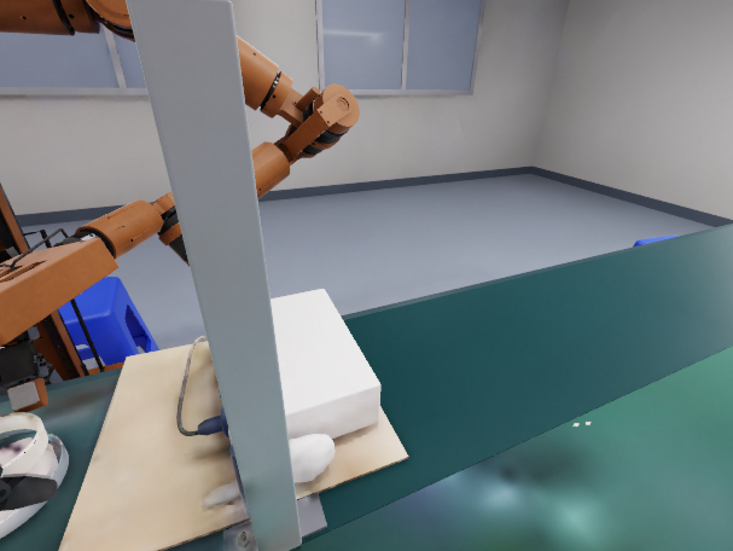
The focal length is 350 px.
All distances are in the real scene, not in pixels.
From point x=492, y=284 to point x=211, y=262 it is 26.8 inches.
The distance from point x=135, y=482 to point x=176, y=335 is 59.9 inches.
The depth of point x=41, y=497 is 11.6 inches.
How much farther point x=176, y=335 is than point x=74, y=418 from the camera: 50.7 inches.
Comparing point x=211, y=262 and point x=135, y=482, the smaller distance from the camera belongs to point x=211, y=262.
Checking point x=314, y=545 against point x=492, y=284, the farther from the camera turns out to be point x=492, y=284.
